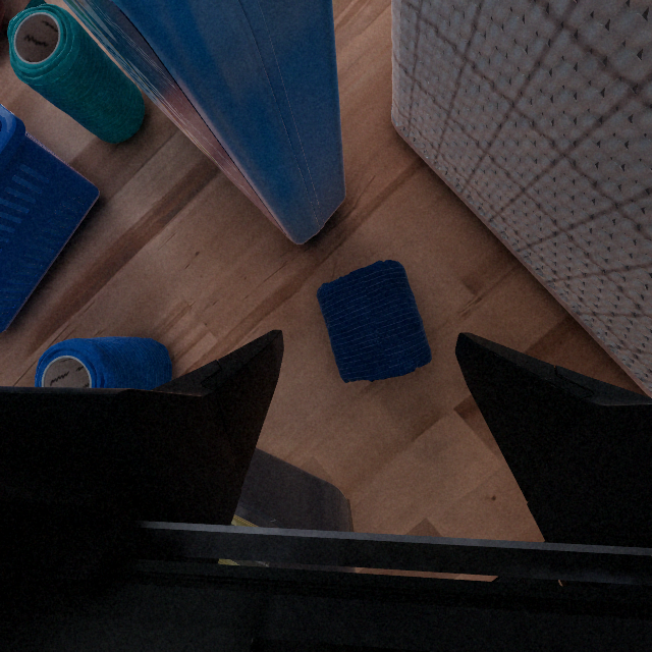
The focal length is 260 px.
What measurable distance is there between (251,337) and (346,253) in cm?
8.5

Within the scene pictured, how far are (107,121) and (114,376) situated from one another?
167mm

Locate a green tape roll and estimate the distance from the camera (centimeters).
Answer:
[34, 39], 14.9 centimeters

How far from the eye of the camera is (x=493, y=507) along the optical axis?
157 mm

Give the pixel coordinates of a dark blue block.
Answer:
(372, 318)

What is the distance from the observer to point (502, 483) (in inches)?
6.18

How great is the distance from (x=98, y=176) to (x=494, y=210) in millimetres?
266

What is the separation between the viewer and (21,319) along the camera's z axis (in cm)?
19.6

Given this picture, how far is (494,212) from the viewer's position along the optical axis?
0.14 metres

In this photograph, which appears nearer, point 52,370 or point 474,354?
point 474,354

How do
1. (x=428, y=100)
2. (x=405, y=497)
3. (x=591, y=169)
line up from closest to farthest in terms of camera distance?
(x=591, y=169) → (x=428, y=100) → (x=405, y=497)

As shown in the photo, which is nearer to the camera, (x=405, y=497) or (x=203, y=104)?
(x=203, y=104)

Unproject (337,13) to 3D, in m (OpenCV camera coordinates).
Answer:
(0.008, -0.209, 0.176)

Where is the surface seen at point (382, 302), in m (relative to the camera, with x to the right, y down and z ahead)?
(0.026, -0.011, 0.119)

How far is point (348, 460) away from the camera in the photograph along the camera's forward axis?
6.58 inches

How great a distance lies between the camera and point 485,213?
150mm

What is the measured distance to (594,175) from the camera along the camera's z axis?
3.41 inches

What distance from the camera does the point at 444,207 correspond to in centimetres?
16.5
